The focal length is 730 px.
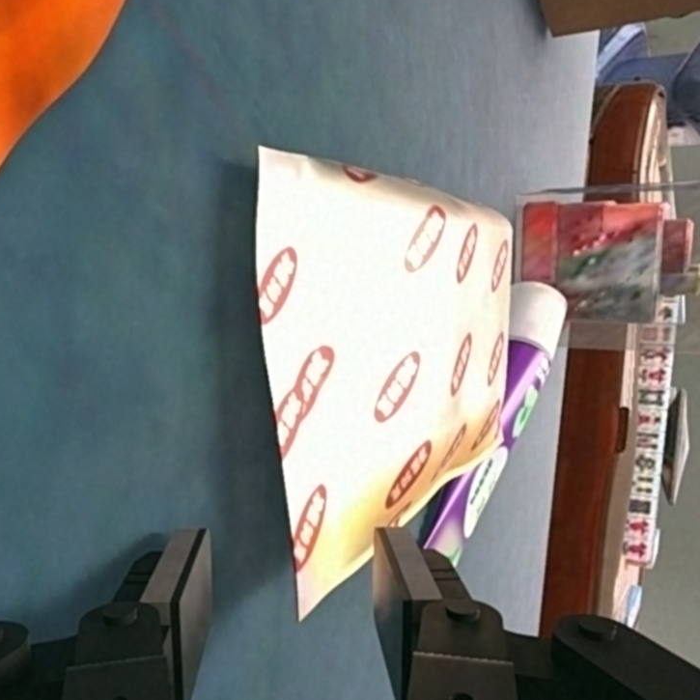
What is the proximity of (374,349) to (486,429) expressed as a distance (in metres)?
0.087

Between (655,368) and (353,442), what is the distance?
108.7 cm

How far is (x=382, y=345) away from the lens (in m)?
0.187

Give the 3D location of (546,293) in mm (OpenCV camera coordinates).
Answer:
(94, -27, 361)

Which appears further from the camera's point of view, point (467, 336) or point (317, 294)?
point (467, 336)

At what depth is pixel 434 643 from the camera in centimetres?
10.1

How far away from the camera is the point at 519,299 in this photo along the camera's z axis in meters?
0.361

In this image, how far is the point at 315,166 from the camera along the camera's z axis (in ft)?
0.589

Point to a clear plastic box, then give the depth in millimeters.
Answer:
(611,266), 400 millimeters

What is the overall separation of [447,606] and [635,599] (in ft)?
4.794

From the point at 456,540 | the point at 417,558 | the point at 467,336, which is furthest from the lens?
the point at 456,540

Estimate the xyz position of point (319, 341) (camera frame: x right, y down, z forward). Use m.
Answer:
(-0.008, -0.002, 0.178)

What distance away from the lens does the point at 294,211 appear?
0.567 feet

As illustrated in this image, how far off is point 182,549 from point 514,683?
0.240 feet

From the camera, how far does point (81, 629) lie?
0.338ft

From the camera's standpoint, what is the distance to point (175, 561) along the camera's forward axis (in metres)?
0.130

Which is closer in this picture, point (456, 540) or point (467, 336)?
point (467, 336)

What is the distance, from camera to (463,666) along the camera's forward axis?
0.087 meters
